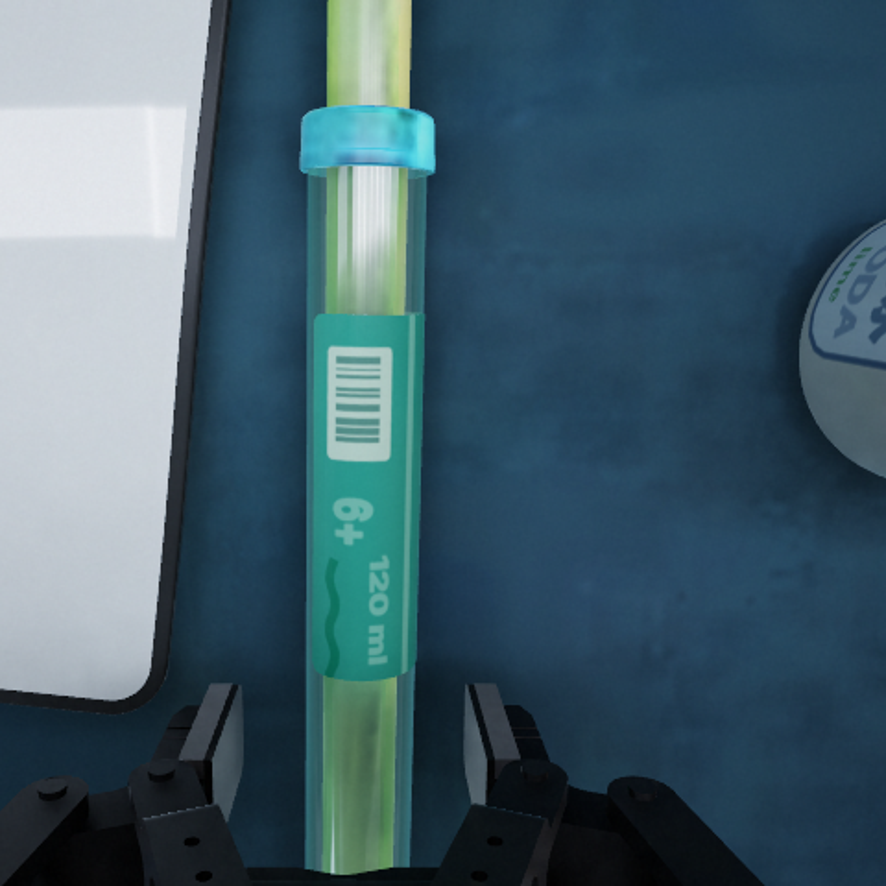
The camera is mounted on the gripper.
Tell me the end-effector-frame translation to the spot at pixel x=115, y=344. (in m) A rough figure will do. Answer in JSON. Use signs: + is right and up and forward.

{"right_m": -0.06, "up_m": 0.09, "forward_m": 0.02}

In order to align with the spot at pixel x=102, y=220, should the arm translate left or right? Answer in JSON.

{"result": "left"}

How far in the gripper's pointing direction does the spot at pixel x=102, y=220 lie beyond the fingertips in m? A rough figure will do. Answer in JSON.

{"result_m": 0.02}

In the wrist camera, up or down from the end effector centerline, how far is the spot at pixel x=102, y=220 in m? A rough figure will do. Answer in JSON. Count up as positive.

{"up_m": 0.11}

